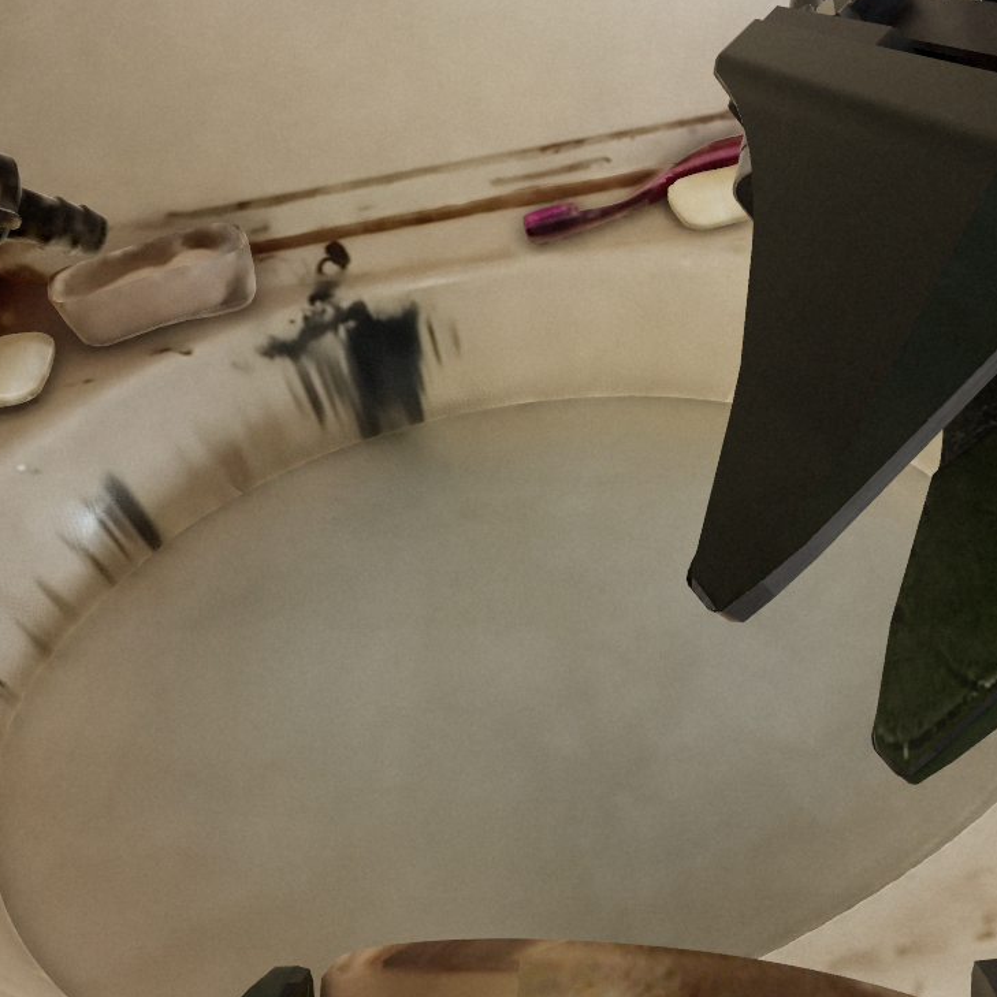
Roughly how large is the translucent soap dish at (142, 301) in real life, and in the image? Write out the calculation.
Actual size ≈ 9.5 cm
Edges: (58, 311), (252, 258)
Size in the image = √((252 - 58)² + (311 - 258)²) = 201 px
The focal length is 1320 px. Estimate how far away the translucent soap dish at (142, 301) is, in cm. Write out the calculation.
Depth = focal length × actual size / size in the image = 1320 × 9.5 / 201 = 62.4 cm
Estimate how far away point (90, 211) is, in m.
0.346
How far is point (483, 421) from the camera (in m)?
0.699
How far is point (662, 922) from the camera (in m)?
0.413
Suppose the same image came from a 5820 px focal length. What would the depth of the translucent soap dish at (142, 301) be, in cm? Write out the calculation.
Depth = focal length × actual size / size in the image = 5820 × 9.5 / 201 = 275.1 cm
